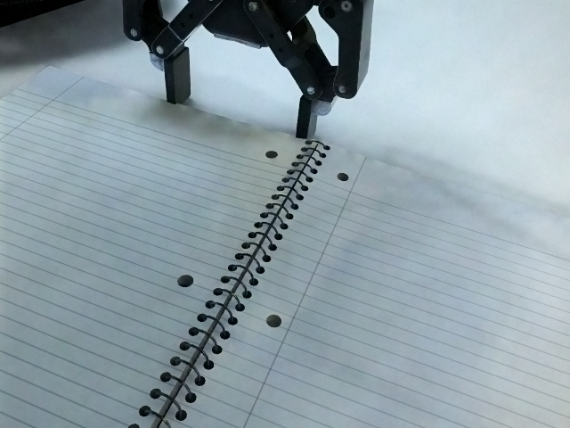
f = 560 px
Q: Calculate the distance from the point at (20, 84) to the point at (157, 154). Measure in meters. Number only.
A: 0.13
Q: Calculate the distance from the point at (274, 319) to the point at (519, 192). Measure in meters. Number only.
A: 0.18
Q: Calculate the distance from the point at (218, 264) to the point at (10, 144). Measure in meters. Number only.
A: 0.16
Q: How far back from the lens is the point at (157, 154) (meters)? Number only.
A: 0.33
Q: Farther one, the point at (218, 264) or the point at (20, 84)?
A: point at (20, 84)
